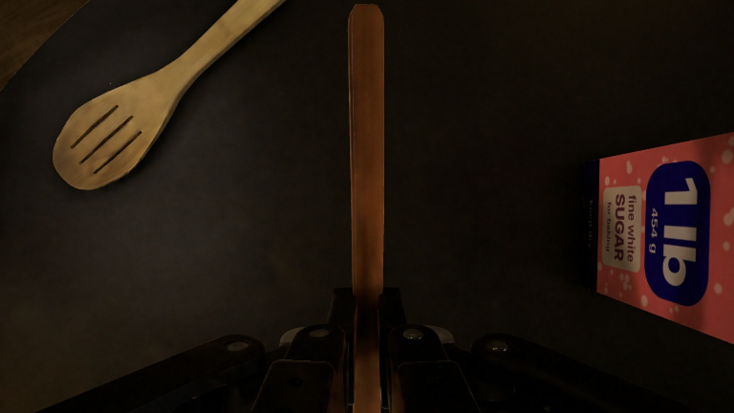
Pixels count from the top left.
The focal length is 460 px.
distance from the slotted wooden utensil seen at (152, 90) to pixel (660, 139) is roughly 38.5cm
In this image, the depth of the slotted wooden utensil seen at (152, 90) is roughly 34.4cm.
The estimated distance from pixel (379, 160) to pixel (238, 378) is 7.2cm.
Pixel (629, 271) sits 29.0cm from the camera.
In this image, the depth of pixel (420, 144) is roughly 35.5cm.
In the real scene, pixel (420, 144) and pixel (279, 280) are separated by 15.0cm, point to point.
